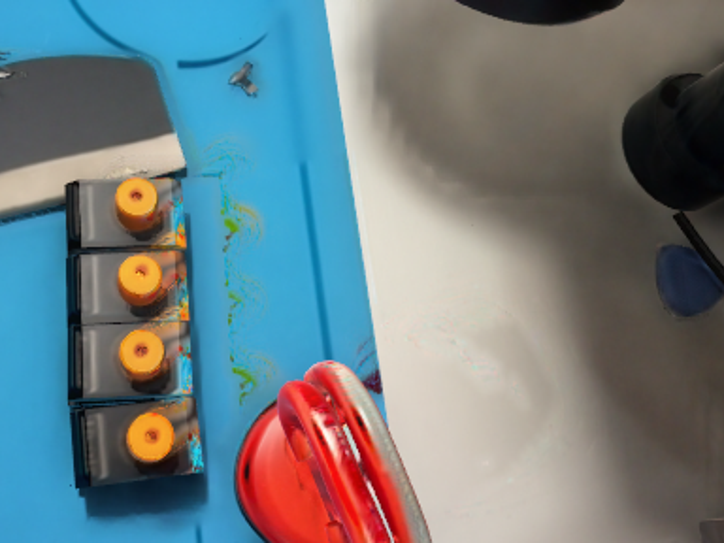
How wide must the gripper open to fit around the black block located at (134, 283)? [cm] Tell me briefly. Around 2.2 centimetres, I'd say.
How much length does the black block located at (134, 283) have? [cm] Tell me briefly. I make the black block located at (134, 283) about 3.7 centimetres.
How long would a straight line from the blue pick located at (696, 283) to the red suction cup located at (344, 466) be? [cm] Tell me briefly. Roughly 19.2 centimetres in a straight line.
